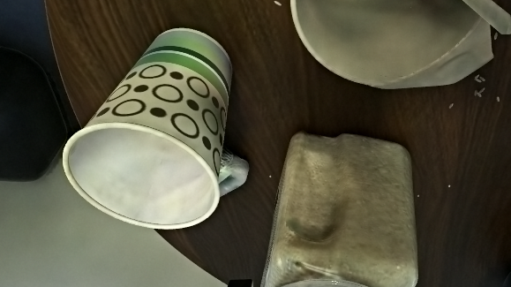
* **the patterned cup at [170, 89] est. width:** 79 millimeters.
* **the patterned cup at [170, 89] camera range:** 281 millimeters.
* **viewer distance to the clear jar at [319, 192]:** 361 millimeters.
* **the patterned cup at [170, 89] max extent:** 124 millimeters.
